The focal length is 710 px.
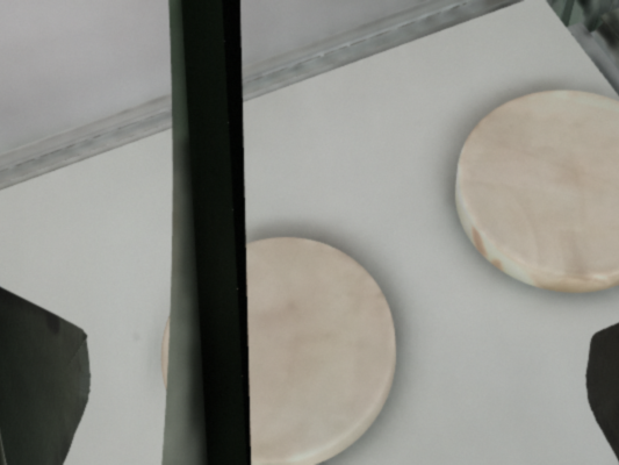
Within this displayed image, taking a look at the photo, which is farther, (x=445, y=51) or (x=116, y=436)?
(x=445, y=51)

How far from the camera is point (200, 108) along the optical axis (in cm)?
2.0

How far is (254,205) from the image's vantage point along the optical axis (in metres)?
0.307

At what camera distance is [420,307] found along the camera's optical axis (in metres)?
0.275

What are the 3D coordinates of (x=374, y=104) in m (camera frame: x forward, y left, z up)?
(0.325, -0.030, 0.058)

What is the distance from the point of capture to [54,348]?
0.107m

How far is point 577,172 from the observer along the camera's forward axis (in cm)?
27.6

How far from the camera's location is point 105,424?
26.8 centimetres

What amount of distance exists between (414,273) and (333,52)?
0.150 meters

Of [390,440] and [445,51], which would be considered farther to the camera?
[445,51]

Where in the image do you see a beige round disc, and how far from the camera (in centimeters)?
(604,188), 27.1 centimeters

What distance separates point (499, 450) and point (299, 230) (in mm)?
116

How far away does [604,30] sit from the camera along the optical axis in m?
0.394

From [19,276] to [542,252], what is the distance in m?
0.214

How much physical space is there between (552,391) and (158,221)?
0.173 metres

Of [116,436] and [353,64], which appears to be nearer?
[116,436]

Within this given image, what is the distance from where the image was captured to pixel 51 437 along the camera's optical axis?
106mm

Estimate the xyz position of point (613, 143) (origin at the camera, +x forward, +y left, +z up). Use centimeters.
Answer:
(28.0, -11.9, 3.5)
